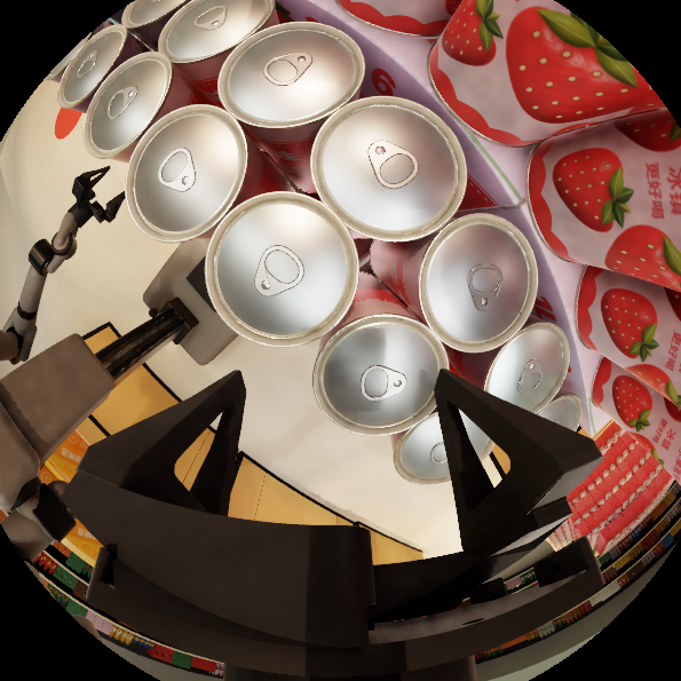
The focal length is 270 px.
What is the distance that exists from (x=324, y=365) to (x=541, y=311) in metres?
0.17

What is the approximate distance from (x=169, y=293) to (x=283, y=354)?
631 millimetres

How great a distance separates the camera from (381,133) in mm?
105

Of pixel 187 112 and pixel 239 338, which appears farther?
pixel 239 338

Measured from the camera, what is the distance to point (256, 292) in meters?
0.13

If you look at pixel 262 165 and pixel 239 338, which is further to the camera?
pixel 239 338

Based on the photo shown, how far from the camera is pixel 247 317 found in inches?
5.44

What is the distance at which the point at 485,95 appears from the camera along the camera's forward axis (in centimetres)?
6.6

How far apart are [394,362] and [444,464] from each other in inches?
3.93

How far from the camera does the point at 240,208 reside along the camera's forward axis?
11.7 cm

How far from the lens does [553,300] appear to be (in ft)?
0.47

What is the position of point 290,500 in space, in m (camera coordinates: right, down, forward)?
(-0.351, 1.112, 1.635)

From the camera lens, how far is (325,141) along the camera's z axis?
109 millimetres

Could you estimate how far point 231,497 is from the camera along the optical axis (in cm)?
129.6

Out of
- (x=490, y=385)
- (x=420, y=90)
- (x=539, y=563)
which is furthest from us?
(x=490, y=385)

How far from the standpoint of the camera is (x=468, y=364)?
18.3 centimetres

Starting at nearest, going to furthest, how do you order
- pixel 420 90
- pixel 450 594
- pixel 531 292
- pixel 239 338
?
pixel 450 594
pixel 420 90
pixel 531 292
pixel 239 338

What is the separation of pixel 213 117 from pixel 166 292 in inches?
45.68

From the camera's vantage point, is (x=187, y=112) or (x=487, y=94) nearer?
(x=487, y=94)

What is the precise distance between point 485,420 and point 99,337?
1.81 metres

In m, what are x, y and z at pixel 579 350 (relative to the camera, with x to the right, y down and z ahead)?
(0.174, 0.009, 0.143)

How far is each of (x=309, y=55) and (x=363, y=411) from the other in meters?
0.21

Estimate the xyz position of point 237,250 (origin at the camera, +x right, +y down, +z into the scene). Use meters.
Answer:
(-0.052, -0.045, 0.125)
